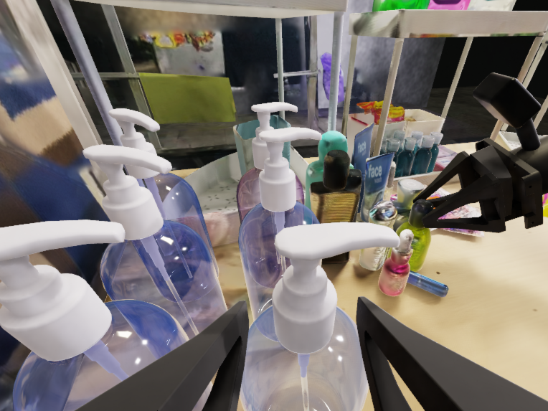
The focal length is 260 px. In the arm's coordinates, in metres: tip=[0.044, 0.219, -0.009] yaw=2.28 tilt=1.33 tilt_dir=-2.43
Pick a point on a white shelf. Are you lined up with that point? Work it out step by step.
White shelf: at (398, 19)
Spot straight below the gripper: (302, 321)
Error right in the picture ≈ 0.139 m
Error up in the picture ≈ 0.386 m
Picture right, in the arm's axes = (cos(yaw), sin(yaw)) = (cos(2.28), sin(2.28)) = (-0.651, 0.759)
Picture up, in the arm's axes = (-sin(yaw), cos(yaw)) = (-0.759, -0.651)
Move = error right × picture right + error up × picture up = 0.139 × (-0.651, 0.759) + 0.386 × (-0.759, -0.651) = (-0.383, -0.146) m
New position = tip + move = (0.044, 0.219) + (-0.383, -0.146) = (-0.339, 0.073) m
Distance to move = √((-0.383)² + (-0.146)²) = 0.410 m
Lined up (within 0.02 m)? 0.410 ≥ 0.02, so no
